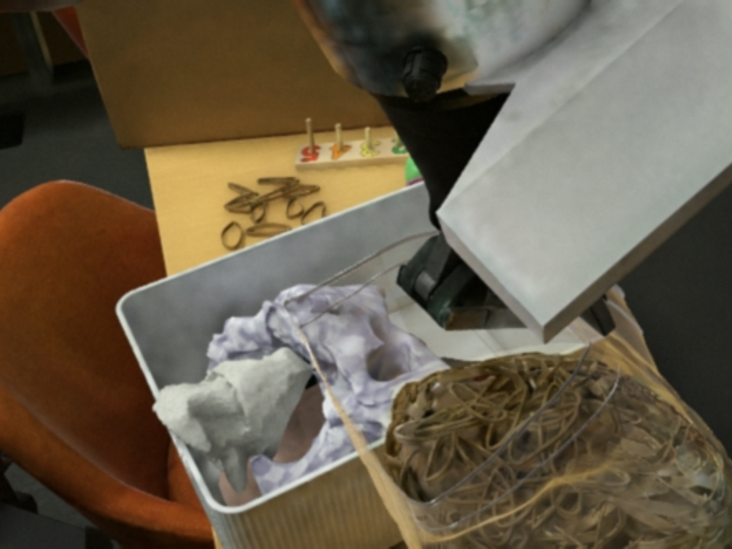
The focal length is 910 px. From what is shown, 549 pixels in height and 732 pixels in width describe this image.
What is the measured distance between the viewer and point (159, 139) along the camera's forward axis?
1.37 metres

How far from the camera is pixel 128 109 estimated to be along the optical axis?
52.37 inches

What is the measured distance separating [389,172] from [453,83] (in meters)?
1.04

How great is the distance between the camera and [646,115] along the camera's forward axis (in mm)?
208

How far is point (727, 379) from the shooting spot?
2.774 feet

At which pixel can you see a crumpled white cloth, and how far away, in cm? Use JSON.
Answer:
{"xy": [235, 427], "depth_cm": 73.1}

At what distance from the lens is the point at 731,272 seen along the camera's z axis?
797 millimetres

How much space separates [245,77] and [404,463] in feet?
3.06

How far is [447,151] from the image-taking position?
271mm

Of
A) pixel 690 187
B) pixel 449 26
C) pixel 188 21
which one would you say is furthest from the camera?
pixel 188 21

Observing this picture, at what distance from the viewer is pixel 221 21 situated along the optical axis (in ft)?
4.08

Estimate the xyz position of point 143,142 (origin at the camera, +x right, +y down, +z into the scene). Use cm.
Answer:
(-33.7, -20.1, 136.8)

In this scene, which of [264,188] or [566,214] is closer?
[566,214]

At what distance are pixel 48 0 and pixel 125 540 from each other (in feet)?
2.99

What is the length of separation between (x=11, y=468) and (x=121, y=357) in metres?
0.75

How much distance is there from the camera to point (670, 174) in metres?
0.20

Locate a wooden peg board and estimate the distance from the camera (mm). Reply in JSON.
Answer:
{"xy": [323, 157], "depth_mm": 1295}

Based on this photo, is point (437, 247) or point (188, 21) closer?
point (437, 247)

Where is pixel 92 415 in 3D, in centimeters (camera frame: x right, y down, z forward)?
(-35.7, 18.4, 117.9)
